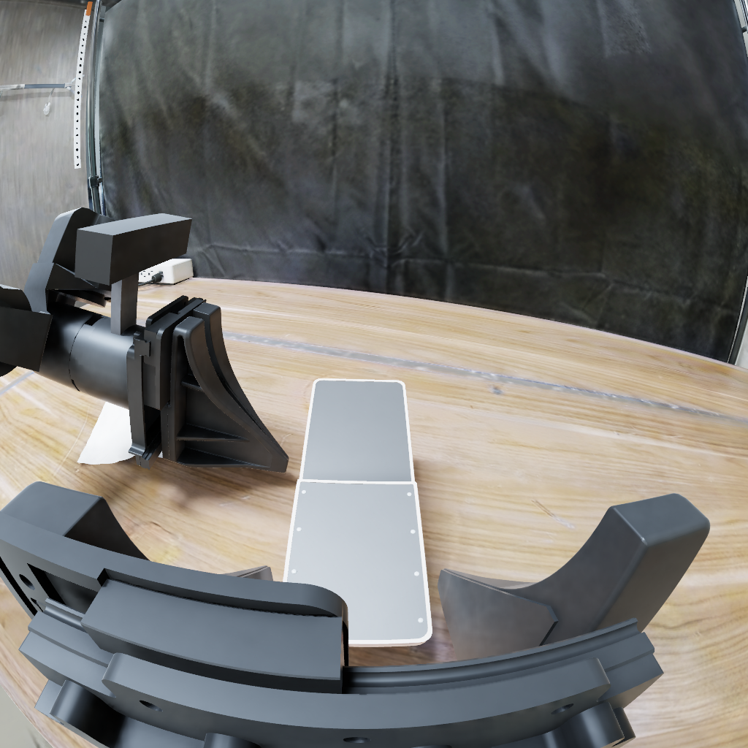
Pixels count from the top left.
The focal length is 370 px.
Fingertips to the rectangular case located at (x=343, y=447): how far?
[A] 13.1 cm
[B] 7.9 cm
[B]
Fingertips to point (x=589, y=483): how far?
[A] 11.5 cm
[B] 22.5 cm
[B]
Fingertips to point (x=299, y=548): how far?
[A] 4.4 cm
[B] 7.0 cm
[C] 1.8 cm
[D] 2.8 cm
[D]
Fingertips to point (x=122, y=292): how far?
[A] 30.2 cm
[B] 8.9 cm
[C] 20.1 cm
[D] 13.4 cm
[C]
